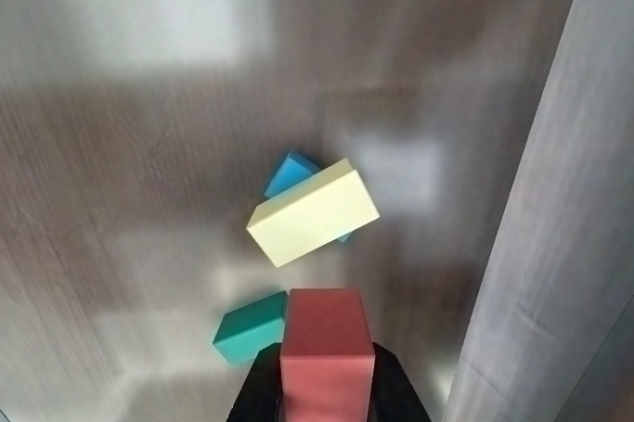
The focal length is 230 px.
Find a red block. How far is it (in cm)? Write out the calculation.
Position in the image: (317, 345)
Edges: (281, 374), (372, 374)
Span in pixels = 372 − 281 = 91 px
Real span ≈ 2.8 cm
Distance from the camera = focal length × real span ÷ span in pixels = 230 × 2.8 ÷ 91 = 7.1 cm
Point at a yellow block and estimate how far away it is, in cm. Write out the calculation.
Position in the image: (342, 196)
Edges: (255, 241), (364, 186)
Span in pixels = √((364 − 255)² + (241 − 186)²) = 122 px
Real span ≈ 6.0 cm
Distance from the camera = focal length × real span ÷ span in pixels = 230 × 6.0 ÷ 122 = 11.3 cm
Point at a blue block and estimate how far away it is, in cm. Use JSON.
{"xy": [280, 184], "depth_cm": 13.6}
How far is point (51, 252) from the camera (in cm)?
17.7
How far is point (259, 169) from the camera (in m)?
0.16
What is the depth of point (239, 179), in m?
0.16
